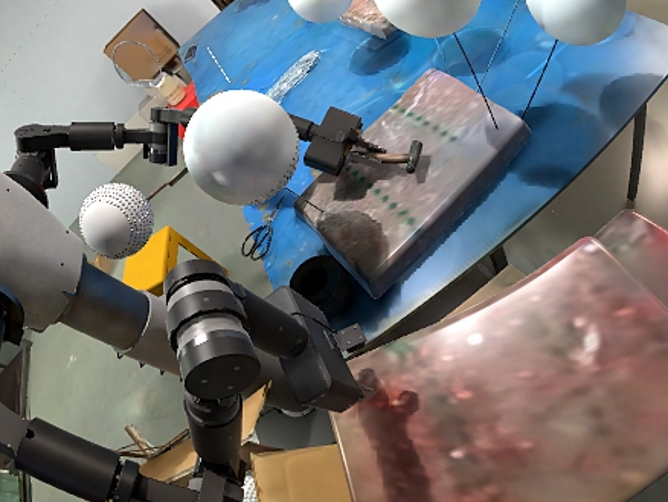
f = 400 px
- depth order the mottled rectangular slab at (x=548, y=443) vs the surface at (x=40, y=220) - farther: the surface at (x=40, y=220)
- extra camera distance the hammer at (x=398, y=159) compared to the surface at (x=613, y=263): 35 cm
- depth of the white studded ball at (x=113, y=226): 85 cm
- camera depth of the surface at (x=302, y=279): 80 cm
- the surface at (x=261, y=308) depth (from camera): 36 cm
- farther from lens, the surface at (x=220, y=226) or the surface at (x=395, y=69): the surface at (x=220, y=226)
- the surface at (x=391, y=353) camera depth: 58 cm
